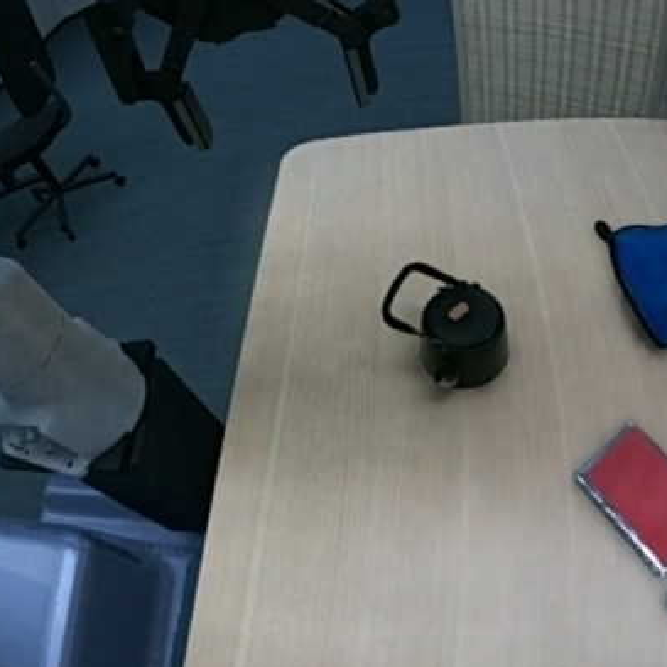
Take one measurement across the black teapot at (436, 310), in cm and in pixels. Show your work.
Actual size ≈ 13.8 cm
Endpoints: (398, 272), (500, 374)
Apparent size = √((500 − 398)² + (374 − 272)²) = 144 px
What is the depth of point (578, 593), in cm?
35.0
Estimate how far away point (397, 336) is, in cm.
53.6
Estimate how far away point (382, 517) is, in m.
0.442
